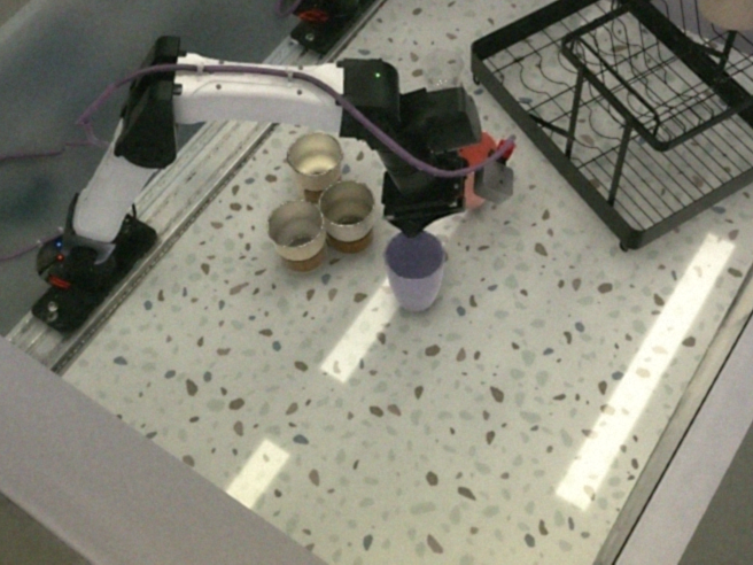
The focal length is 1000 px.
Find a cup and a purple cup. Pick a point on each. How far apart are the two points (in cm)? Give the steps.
Cup: at (352, 238), depth ≈ 138.1 cm
Purple cup: at (404, 261), depth ≈ 136.2 cm
Gap across the image ≈ 7.6 cm
Depth gap = 138.1 - 136.2 = 1.9 cm
Distance = sqrt(gap across the image^2 + depth gap^2) = sqrt(7.6^2 + 1.9^2) = 7.8 cm
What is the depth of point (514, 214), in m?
1.440
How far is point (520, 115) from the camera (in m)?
1.471
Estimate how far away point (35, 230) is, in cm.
148.6
